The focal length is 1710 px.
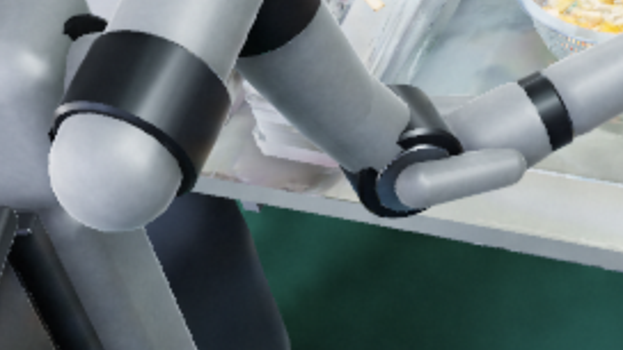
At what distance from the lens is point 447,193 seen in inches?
50.35

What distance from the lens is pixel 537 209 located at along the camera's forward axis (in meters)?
1.600

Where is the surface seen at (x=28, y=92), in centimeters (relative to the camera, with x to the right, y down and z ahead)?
(-17.2, -5.0, 105.3)

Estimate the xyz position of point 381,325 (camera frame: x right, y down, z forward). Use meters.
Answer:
(0.106, 0.230, 2.587)

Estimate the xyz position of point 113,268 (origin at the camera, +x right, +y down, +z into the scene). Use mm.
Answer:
(-134, 64, 1166)

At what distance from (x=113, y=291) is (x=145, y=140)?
188 millimetres

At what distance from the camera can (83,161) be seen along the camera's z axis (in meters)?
1.011

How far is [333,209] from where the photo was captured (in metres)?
1.686

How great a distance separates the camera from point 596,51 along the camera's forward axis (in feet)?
4.372

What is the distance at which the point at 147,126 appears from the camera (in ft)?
3.327

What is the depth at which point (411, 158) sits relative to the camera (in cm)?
127.4

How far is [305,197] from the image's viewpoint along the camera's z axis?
5.553 ft

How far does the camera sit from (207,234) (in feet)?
7.106
